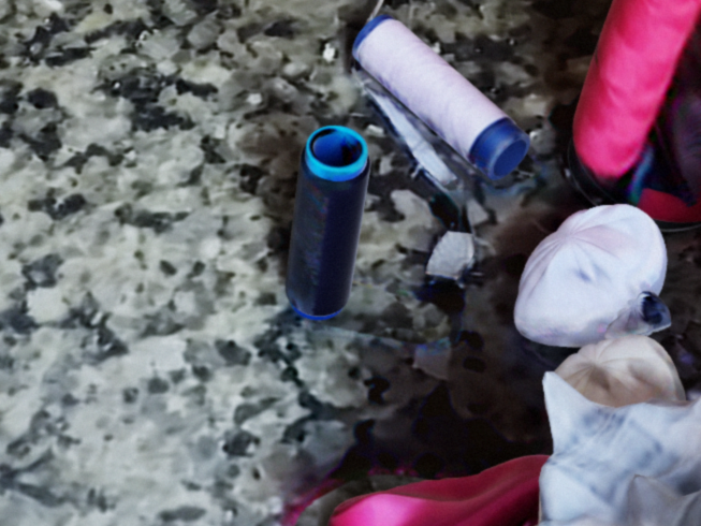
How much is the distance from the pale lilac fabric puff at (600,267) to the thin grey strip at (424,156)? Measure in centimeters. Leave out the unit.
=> 7.2
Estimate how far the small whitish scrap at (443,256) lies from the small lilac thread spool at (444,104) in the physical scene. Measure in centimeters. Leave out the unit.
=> 4.5
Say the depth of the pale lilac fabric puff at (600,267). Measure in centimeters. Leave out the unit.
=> 50.1
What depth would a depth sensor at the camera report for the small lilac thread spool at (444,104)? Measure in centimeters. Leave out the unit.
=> 55.0
